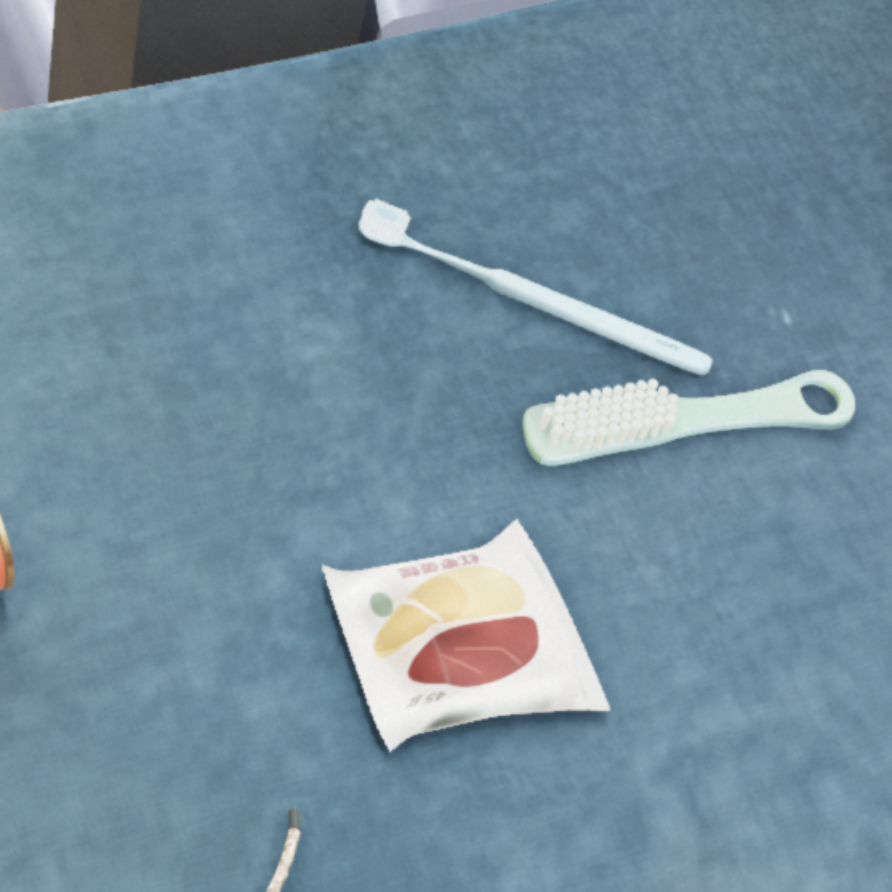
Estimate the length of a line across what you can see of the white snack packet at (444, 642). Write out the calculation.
Real size ≈ 10.2 cm
Opposite edges: (355, 664), (568, 613)
Size in the image = sqrt((568 - 355)^2 + (664 - 613)^2) = 219 px
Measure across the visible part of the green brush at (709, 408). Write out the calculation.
Real size ≈ 16.5 cm
Opposite edges: (523, 433), (850, 390)
Size in the image = sqrt((850 - 523)^2 + (433 - 390)^2) = 330 px
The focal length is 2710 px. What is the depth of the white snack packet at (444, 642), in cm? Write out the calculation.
Distance from the camera = focal length * real size / size in the image = 2710 * 10.2 / 219 = 126.2 cm
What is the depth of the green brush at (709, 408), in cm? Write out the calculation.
Distance from the camera = focal length * real size / size in the image = 2710 * 16.5 / 330 = 135.5 cm
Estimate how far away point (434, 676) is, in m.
1.184
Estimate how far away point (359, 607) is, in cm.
121.3
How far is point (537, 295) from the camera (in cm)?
132.3
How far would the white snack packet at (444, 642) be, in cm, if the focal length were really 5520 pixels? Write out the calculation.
Distance from the camera = focal length * real size / size in the image = 5520 * 10.2 / 219 = 257.1 cm
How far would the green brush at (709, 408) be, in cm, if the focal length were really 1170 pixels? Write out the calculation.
Distance from the camera = focal length * real size / size in the image = 1170 * 16.5 / 330 = 58.5 cm
